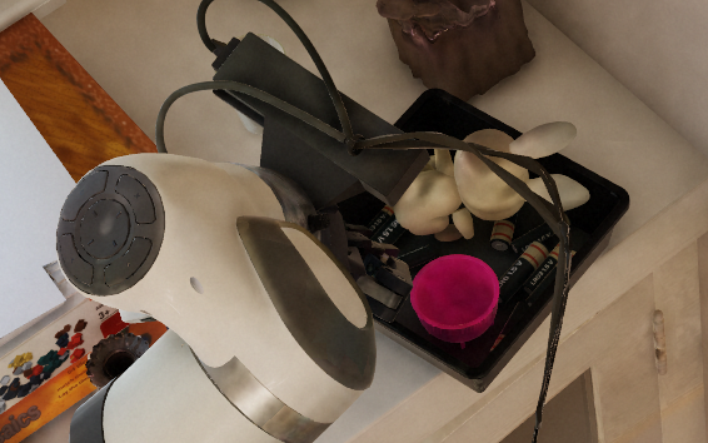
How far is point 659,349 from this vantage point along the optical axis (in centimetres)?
172.0

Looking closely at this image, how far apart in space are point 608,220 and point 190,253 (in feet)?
1.36

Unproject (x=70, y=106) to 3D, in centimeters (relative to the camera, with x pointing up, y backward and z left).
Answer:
(8.1, -160.2, 20.1)

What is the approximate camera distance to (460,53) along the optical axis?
5.186 ft

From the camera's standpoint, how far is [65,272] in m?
1.17

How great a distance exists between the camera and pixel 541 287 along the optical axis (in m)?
1.50

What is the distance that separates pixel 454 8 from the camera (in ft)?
5.07

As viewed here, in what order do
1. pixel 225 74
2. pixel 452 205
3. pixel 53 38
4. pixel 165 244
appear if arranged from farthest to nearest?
pixel 53 38
pixel 452 205
pixel 225 74
pixel 165 244

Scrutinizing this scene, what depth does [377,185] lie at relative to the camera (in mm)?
1283

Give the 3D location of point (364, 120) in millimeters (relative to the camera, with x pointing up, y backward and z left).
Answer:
(58, -1298, -6)

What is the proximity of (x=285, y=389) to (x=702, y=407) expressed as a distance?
0.77 metres

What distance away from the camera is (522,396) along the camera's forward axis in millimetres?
1629

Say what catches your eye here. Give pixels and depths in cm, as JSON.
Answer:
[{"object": "brown rustic decoration", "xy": [444, 31], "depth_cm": 156.4}, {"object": "pink cup", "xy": [463, 295], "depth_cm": 151.7}]

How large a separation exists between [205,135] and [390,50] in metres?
0.15

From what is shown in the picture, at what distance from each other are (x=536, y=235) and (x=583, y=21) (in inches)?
6.72

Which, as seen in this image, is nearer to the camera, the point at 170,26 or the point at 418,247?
the point at 418,247

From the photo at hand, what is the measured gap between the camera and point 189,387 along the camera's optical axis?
1167 mm

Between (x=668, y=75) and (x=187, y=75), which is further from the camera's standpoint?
(x=187, y=75)
